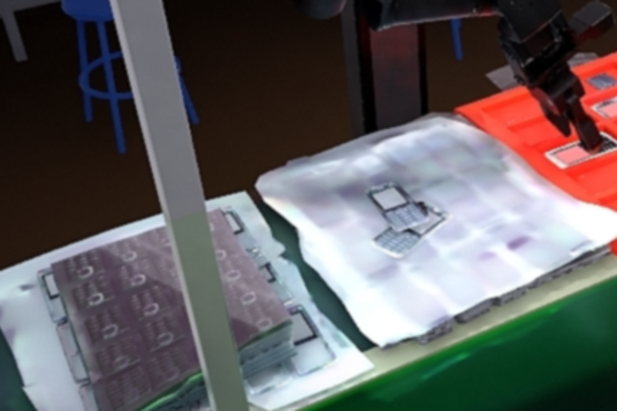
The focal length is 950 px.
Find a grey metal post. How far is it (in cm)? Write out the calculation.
Pixel: (185, 231)
Edge pixels: (150, 162), (194, 151)
Size in the image = sqrt((194 - 150)^2 + (162 - 151)^2) = 45 px
Physical size: about 4.3 cm
Depth = focal length * physical size / size in the image = 950 * 4.3 / 45 = 90.8 cm
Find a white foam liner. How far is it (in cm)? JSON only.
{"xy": [458, 259], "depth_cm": 134.3}
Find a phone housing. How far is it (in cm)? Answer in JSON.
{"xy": [394, 194], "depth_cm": 147.2}
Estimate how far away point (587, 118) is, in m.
1.478
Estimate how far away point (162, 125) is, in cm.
88.3
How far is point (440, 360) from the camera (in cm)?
123.2
